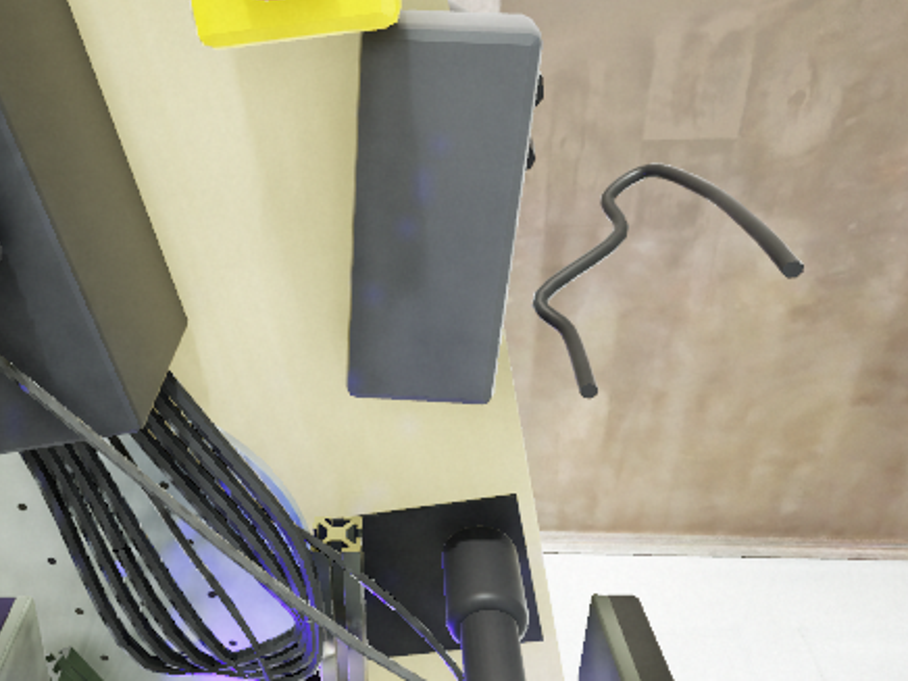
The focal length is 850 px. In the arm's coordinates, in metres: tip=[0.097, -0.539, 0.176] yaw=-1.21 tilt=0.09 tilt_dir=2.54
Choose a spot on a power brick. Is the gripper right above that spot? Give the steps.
Power brick: at (448, 300)
Where the gripper would land: (369, 177)
Error right in the image ≈ 0.033 m
Error up in the image ≈ -0.052 m
Image right, in the arm's axes = (cos(yaw), sin(yaw)) = (cos(-1.21), sin(-1.21)) = (0.353, -0.936)
Image up, in the arm's axes = (-sin(yaw), cos(yaw)) = (0.936, 0.353)
Move = error right · image right + error up · image up = 0.033 · (0.353, -0.936) + (-0.052) · (0.936, 0.353) = (-0.037, -0.049) m
New position = tip + move = (0.097, -0.539) + (-0.037, -0.049) = (0.060, -0.588) m
Length of the move = √((-0.037)² + (-0.049)²) = 0.061 m
Lined up (within 0.02 m)? 0.061 ≥ 0.02, so no
